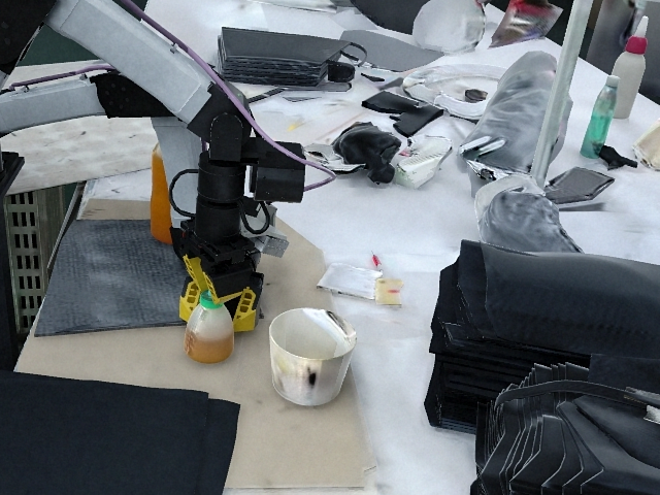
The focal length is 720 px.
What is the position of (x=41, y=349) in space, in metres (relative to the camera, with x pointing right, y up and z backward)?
(-0.386, -0.136, -0.971)

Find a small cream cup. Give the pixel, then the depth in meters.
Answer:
(317, 345), 0.997 meters

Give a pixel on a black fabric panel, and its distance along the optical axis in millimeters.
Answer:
[216, 440], 860 millimeters

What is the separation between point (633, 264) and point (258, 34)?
163.8cm

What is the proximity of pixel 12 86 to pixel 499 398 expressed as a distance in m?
0.837

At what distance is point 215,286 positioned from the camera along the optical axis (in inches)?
35.51

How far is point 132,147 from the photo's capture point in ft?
5.265

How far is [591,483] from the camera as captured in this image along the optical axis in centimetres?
54.8

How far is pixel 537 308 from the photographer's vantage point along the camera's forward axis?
0.882 metres

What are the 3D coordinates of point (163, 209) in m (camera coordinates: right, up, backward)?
(-0.277, 0.063, -1.208)

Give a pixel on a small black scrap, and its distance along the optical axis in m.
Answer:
(612, 154), 1.885 m

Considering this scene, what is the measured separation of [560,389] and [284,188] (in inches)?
15.26

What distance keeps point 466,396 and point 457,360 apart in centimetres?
4.8

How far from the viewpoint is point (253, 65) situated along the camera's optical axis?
2103mm

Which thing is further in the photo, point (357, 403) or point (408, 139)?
point (408, 139)

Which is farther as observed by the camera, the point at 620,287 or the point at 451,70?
the point at 451,70

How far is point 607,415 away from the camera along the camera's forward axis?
69.8 cm

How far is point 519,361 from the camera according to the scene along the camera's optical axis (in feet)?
2.892

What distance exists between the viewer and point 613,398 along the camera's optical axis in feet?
2.342

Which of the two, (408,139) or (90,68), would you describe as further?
(408,139)
